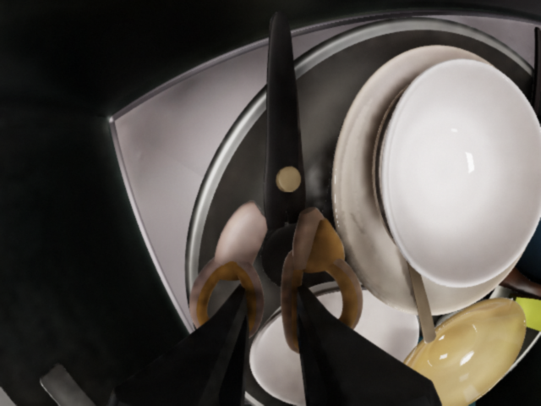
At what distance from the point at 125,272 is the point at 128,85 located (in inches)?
5.83

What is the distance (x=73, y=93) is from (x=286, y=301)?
19.0 cm

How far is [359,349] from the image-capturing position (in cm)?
4.8

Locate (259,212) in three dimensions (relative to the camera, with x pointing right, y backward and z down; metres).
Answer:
(-0.004, -0.088, 0.004)

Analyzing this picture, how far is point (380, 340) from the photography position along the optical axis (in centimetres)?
15.2

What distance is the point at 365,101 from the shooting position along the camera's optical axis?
97 millimetres

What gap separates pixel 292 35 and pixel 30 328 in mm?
255

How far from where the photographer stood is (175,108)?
16.7 centimetres

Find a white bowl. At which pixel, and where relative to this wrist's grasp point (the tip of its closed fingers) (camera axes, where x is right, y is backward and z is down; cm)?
[452, 213], offset (11.7, -1.9, -3.4)

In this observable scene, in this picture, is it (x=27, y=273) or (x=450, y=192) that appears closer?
(x=27, y=273)

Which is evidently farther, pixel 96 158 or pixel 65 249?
pixel 96 158

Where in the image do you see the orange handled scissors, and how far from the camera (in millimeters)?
(291, 190), 86 millimeters

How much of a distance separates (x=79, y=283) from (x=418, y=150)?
234mm

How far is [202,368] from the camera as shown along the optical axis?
43mm

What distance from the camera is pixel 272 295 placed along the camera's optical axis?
0.18 meters

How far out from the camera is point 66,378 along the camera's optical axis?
0.250ft

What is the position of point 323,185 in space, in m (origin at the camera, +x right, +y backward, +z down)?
(0.036, -0.162, -0.012)

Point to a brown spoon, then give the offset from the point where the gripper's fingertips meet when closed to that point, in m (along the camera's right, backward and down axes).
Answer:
(419, 291), offset (0.083, -0.005, 0.009)

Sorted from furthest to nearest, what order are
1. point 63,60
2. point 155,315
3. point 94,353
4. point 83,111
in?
1. point 155,315
2. point 83,111
3. point 94,353
4. point 63,60

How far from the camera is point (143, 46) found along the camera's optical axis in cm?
11.1
